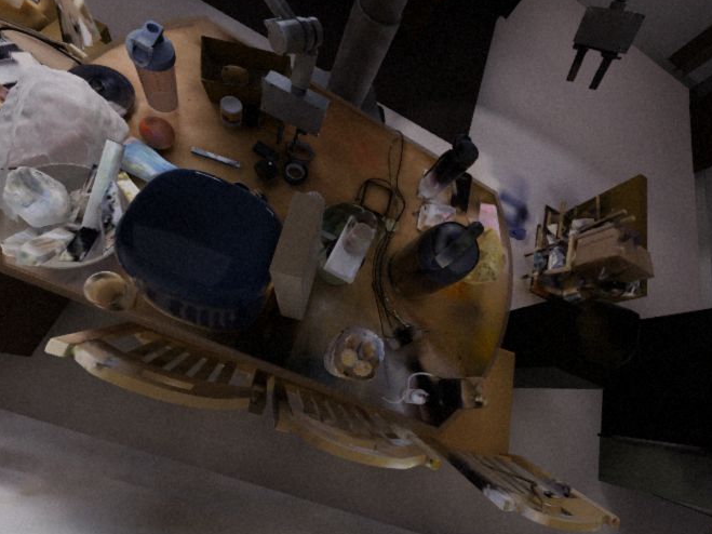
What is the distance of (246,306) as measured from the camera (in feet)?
2.032

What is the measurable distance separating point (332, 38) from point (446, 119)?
2.745 feet

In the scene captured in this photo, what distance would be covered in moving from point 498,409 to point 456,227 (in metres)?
0.877

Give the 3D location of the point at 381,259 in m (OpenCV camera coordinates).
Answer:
(0.076, -0.017, 1.012)

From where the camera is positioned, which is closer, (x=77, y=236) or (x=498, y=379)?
(x=77, y=236)

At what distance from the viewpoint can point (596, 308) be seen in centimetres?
130.7

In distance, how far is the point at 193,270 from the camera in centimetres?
56.3

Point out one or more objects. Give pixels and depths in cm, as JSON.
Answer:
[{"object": "large white plastic bag", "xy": [66, 112], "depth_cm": 74.3}, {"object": "electric kettle", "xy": [445, 242], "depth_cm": 80.9}, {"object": "dark blue air fryer", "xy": [189, 262], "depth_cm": 56.4}]

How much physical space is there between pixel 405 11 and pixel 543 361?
2181mm

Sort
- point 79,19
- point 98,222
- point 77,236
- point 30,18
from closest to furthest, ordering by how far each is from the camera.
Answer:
point 77,236 < point 98,222 < point 79,19 < point 30,18

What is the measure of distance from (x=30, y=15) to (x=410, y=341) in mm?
1547

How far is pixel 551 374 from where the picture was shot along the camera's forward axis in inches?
56.93

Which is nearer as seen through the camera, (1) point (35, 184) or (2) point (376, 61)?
(1) point (35, 184)

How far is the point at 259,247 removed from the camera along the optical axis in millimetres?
606

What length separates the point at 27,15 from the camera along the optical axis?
122.5cm

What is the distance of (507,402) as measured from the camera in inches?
53.49

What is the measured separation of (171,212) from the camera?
1.893 feet

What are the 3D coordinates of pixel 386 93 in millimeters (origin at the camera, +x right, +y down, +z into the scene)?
(191, -1043, 2212)
